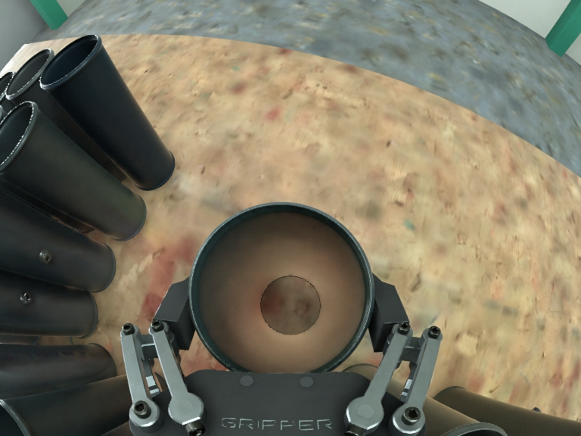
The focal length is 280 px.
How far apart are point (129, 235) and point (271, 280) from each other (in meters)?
0.248

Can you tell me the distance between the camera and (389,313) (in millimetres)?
114

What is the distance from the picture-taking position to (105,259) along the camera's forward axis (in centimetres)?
37.6

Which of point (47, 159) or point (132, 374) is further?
point (47, 159)

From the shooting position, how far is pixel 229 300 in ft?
0.648

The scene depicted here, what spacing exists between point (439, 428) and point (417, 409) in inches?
4.03

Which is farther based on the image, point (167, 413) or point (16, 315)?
point (16, 315)

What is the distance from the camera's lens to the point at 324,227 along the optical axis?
14.8cm

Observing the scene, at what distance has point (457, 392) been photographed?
30.3 centimetres

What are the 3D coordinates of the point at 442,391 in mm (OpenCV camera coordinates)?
(230, 264, 328)

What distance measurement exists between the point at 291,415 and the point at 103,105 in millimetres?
346

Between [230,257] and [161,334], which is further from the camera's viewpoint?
[230,257]

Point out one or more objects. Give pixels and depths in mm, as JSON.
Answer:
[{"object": "dark grey cylinder", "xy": [51, 241], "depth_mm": 254}]

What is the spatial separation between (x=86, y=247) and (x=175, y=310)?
326 mm

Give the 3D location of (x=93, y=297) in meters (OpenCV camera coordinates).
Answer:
(-0.332, 0.133, 0.382)

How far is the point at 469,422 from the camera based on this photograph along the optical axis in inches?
4.41

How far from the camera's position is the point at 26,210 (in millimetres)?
220

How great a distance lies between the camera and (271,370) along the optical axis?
12.9 cm
